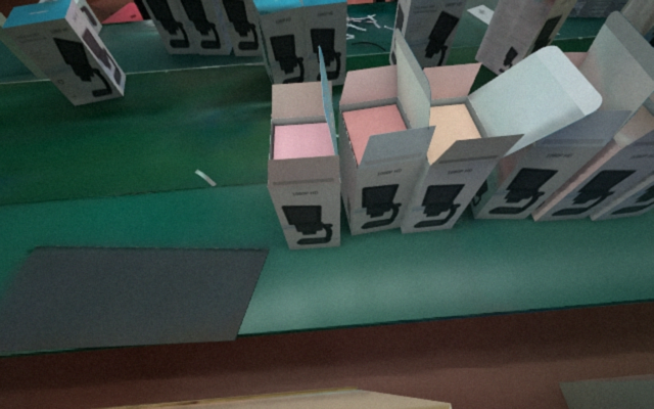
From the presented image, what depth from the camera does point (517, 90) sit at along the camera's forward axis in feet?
1.531

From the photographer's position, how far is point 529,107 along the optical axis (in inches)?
17.52

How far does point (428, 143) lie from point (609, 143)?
0.999 feet

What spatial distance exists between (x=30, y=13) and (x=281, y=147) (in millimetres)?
831

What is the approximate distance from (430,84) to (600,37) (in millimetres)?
252

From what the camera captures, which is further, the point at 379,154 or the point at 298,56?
the point at 298,56

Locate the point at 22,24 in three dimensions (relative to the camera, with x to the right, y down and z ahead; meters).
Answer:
(-0.750, -0.445, 0.732)

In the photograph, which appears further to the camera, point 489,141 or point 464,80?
point 464,80

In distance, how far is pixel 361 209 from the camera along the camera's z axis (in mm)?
559

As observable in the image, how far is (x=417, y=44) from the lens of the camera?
840 mm

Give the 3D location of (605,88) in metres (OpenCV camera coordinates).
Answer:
(0.421, -0.176, 0.449)

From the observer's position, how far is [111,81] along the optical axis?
0.895 metres

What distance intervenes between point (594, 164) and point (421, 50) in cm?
54.8

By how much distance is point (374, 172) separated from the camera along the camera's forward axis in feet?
1.531

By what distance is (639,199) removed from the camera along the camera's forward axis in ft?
1.916

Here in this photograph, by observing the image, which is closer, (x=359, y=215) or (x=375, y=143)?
(x=375, y=143)

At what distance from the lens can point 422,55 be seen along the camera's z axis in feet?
2.858
